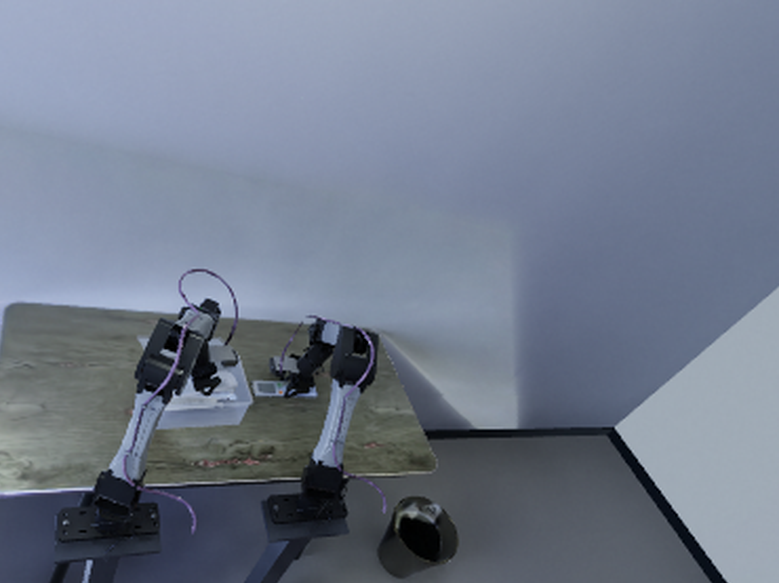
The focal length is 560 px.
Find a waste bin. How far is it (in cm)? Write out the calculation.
Position in the image: (409, 531)
Opposite edges: (385, 570), (444, 511)
Apparent size = √((444 - 385)² + (570 - 511)²) = 83 px
Actual size ≈ 32.1 cm
Distance from the camera = focal length × actual size / apparent size = 560 × 32.1 / 83 = 216.6 cm
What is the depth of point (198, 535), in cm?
205.4
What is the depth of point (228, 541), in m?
2.076
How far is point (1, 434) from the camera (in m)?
1.282
